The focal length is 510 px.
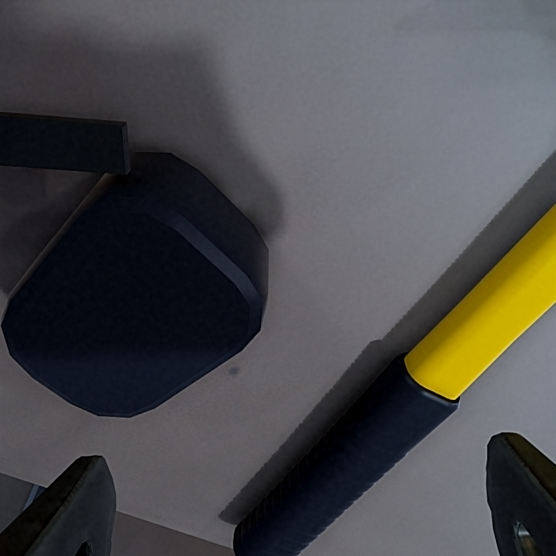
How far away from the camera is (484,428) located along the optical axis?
0.221 m

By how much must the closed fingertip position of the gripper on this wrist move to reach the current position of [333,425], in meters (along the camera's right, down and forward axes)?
(0.019, 0.024, 0.110)

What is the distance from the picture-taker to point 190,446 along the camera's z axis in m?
0.226

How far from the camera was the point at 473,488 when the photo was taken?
0.801 ft

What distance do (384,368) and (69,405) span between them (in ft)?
0.427

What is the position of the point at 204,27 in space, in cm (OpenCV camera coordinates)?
(-2.0, -6.6, 13.4)

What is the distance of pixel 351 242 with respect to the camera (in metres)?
0.170

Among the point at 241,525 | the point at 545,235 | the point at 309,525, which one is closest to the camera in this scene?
the point at 545,235

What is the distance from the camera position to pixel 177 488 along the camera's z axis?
0.242m

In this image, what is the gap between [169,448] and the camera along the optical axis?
0.742 feet

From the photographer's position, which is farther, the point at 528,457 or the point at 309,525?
the point at 309,525

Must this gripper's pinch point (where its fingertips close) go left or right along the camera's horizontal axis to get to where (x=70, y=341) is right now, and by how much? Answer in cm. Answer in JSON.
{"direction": "left", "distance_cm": 6.4}

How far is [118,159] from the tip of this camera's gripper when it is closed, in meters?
0.080

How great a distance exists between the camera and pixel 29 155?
0.120m

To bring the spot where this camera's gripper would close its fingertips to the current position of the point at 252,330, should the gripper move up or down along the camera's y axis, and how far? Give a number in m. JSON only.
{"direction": "up", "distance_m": 0.022}

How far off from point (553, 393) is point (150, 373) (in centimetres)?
16.4

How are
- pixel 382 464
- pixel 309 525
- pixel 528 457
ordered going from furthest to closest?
pixel 309 525 → pixel 382 464 → pixel 528 457

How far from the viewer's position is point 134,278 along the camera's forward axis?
13.5 cm

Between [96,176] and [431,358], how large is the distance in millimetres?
126

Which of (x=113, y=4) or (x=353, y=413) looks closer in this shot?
(x=113, y=4)

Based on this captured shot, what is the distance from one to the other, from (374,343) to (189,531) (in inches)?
5.94

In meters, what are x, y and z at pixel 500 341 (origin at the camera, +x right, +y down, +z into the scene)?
(0.074, 0.021, 0.169)

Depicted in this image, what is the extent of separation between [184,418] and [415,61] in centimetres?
16.2

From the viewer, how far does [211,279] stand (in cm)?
13.6

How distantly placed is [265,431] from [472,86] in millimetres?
156

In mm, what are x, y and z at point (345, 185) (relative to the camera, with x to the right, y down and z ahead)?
(21, -29, 159)

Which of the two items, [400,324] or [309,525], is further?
[309,525]
